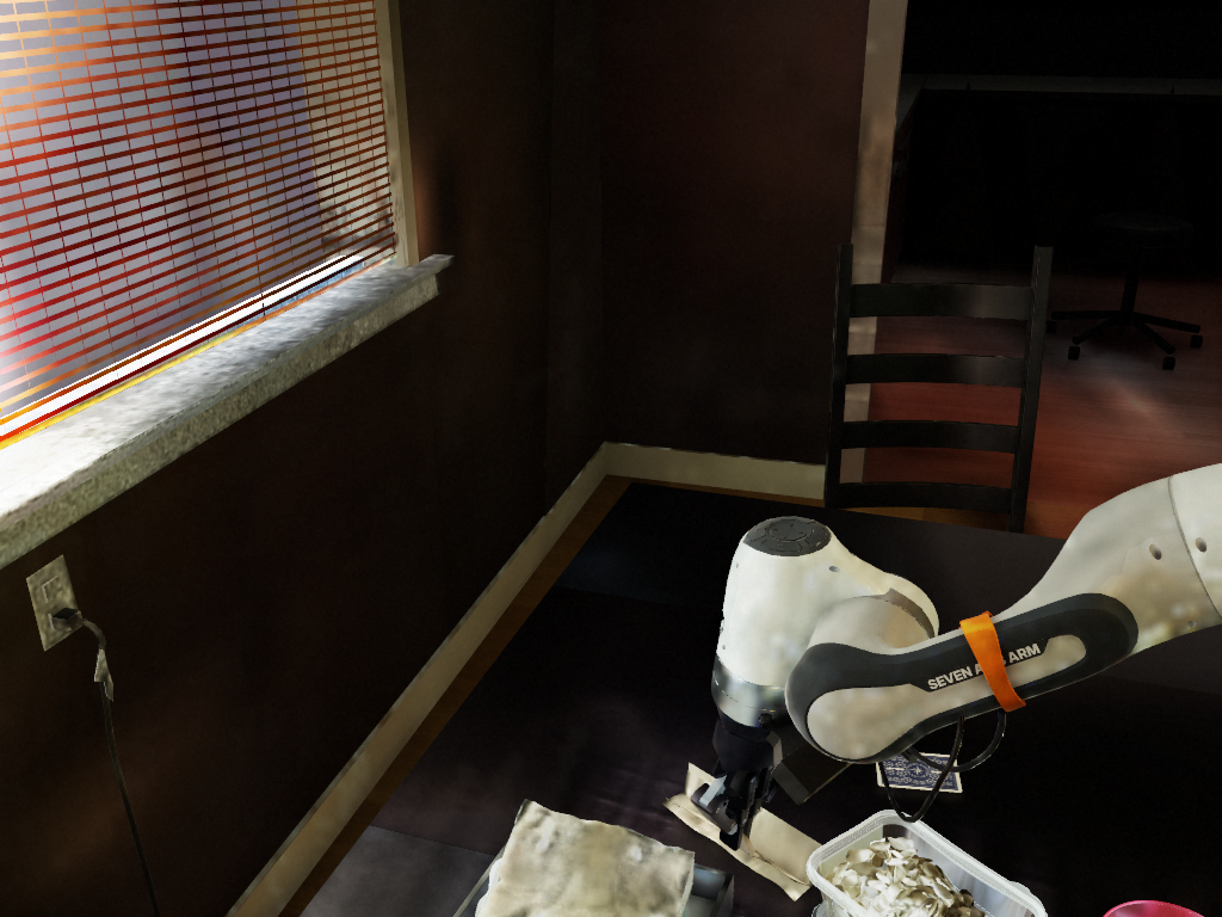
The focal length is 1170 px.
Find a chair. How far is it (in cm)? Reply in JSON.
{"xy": [862, 296], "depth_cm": 222.7}
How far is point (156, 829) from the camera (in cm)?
173.5
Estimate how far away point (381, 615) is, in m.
2.371
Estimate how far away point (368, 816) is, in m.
2.317
